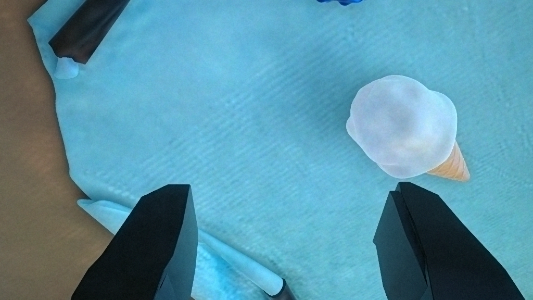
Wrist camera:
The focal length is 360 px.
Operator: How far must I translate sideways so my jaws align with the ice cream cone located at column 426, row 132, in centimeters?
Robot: 5.7 cm to the right
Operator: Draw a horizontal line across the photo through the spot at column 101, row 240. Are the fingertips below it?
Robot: no
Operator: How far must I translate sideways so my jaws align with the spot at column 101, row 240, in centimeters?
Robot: 9.8 cm to the left
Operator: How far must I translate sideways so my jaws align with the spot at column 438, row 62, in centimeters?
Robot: 7.7 cm to the right
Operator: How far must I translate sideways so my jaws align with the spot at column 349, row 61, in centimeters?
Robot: 3.3 cm to the right
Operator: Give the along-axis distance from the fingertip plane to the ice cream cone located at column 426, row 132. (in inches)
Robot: 1.7 in
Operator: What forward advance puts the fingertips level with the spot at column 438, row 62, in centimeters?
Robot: 9.1 cm
